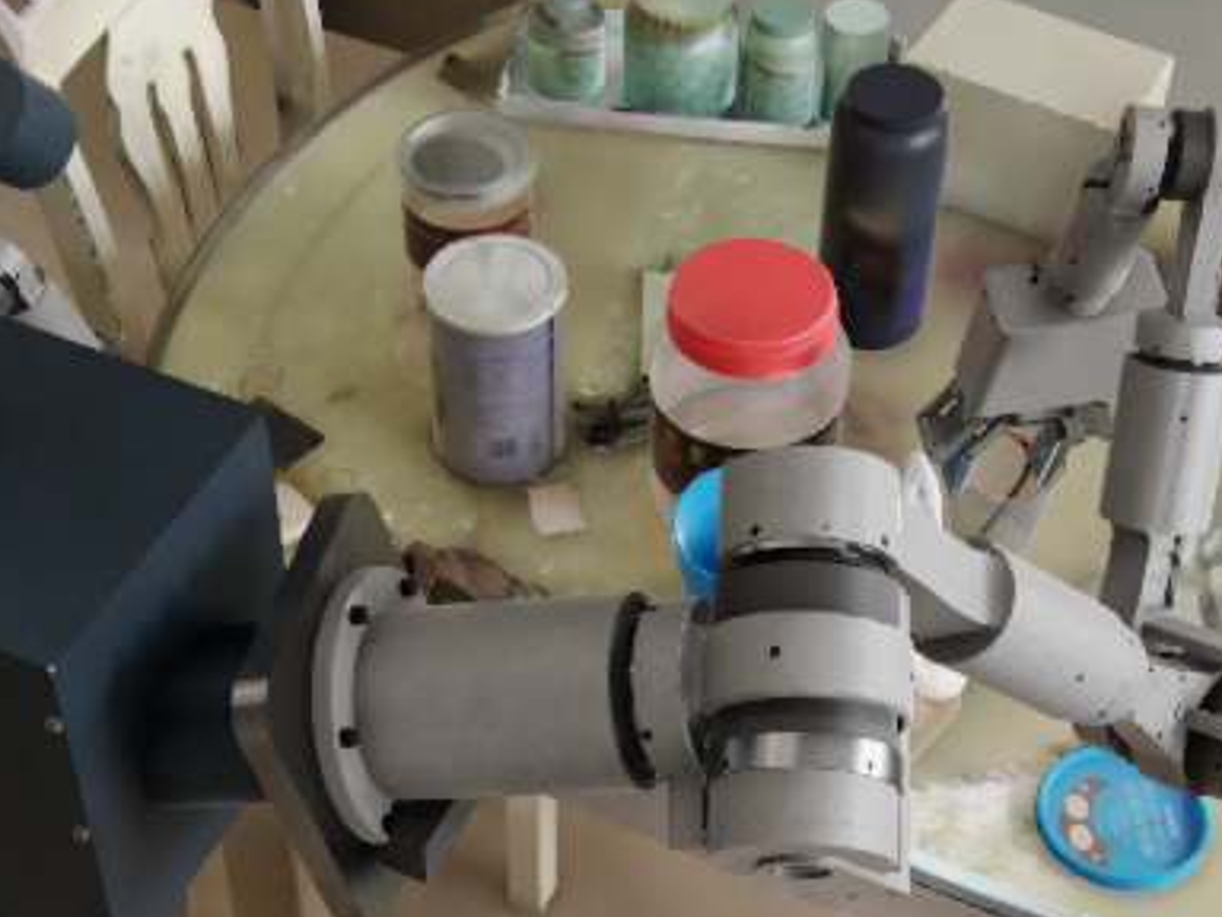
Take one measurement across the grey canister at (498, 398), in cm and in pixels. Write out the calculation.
Real size ≈ 9.6 cm
Edges: (432, 400), (562, 397)
Apparent size = √((562 - 432)² + (400 - 397)²) = 130 px
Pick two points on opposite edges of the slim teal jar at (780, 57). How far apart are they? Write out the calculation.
Real size ≈ 6.6 cm
Edges: (741, 54), (817, 60)
Apparent size = √((817 - 741)² + (60 - 54)²) = 76 px
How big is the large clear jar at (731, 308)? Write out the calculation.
Real size ≈ 11.8 cm
Edges: (665, 308), (836, 308)
Apparent size = 836 - 665 = 171 px
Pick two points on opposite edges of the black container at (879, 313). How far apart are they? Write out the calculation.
Real size ≈ 23.4 cm
Edges: (859, 349), (900, 64)
Apparent size = √((900 - 859)² + (349 - 64)²) = 288 px
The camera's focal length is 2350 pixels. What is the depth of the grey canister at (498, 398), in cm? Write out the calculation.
Depth = focal length · real size / apparent size = 2350 · 9.6 / 130 = 173.5 cm
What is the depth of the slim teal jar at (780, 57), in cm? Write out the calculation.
Depth = focal length · real size / apparent size = 2350 · 6.6 / 76 = 204.1 cm
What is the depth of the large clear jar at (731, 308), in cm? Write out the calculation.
Depth = focal length · real size / apparent size = 2350 · 11.8 / 171 = 162.2 cm
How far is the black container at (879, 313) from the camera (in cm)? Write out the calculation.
Depth = focal length · real size / apparent size = 2350 · 23.4 / 288 = 190.9 cm
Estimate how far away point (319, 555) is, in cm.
97.9
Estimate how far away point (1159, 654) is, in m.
1.227
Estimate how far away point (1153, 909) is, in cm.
152.8
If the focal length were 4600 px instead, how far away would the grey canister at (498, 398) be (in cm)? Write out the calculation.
Depth = focal length · real size / apparent size = 4600 · 9.6 / 130 = 339.7 cm
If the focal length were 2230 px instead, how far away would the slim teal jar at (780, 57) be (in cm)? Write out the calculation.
Depth = focal length · real size / apparent size = 2230 · 6.6 / 76 = 193.7 cm
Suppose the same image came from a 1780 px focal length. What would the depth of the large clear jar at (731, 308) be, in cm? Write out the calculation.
Depth = focal length · real size / apparent size = 1780 · 11.8 / 171 = 122.8 cm
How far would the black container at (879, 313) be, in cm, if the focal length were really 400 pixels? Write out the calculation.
Depth = focal length · real size / apparent size = 400 · 23.4 / 288 = 32.5 cm
